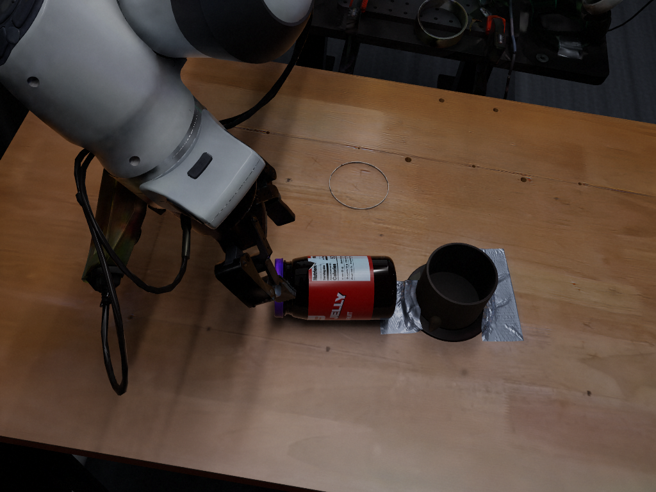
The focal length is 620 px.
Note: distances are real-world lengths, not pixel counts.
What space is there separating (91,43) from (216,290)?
38.3cm

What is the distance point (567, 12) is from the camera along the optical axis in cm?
107.5

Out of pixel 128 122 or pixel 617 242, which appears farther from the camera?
pixel 617 242

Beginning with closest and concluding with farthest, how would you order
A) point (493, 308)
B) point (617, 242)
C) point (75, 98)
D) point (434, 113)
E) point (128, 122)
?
point (75, 98), point (128, 122), point (493, 308), point (617, 242), point (434, 113)

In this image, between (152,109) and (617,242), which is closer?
(152,109)

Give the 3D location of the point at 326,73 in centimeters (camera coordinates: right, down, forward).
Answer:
(-0.2, -25.8, 93.4)

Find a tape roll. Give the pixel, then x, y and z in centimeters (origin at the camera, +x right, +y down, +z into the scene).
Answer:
(441, 43), at (18.2, -32.3, 99.9)

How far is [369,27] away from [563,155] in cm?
37.9

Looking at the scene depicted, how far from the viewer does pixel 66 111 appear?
39.7 cm

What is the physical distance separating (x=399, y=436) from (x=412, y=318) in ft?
0.448

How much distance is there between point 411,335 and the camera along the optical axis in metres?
0.710

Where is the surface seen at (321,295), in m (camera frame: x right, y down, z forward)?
(-0.007, 0.052, 0.659)

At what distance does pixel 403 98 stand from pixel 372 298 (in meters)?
0.379

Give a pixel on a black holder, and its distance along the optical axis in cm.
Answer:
(457, 312), 67.7 cm

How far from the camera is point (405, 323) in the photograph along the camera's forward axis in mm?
717

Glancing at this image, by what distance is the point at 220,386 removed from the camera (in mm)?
660

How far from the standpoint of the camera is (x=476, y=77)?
3.418ft

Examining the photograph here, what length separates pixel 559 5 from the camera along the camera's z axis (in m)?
1.067

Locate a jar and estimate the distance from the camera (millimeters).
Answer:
(334, 288), 659 millimeters

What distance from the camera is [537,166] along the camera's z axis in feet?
2.839
